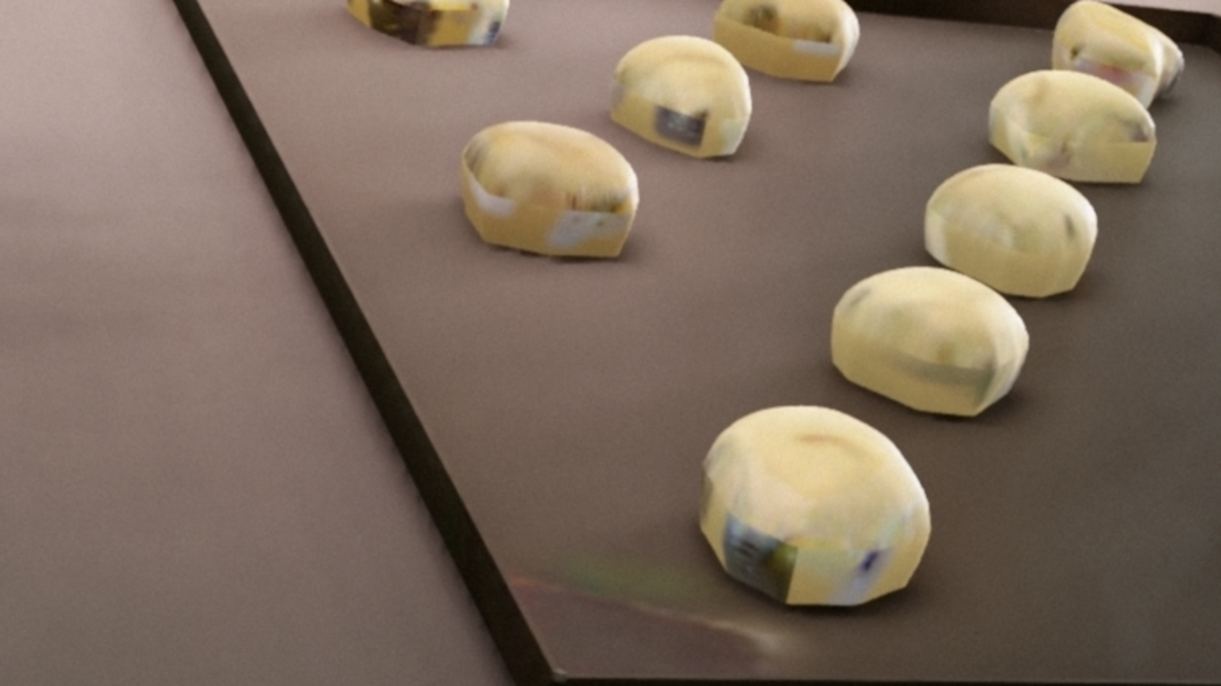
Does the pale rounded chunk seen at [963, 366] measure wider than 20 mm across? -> Yes.
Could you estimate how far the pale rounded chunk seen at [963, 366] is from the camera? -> The distance between the lens and the pale rounded chunk seen at [963, 366] is 578 mm.
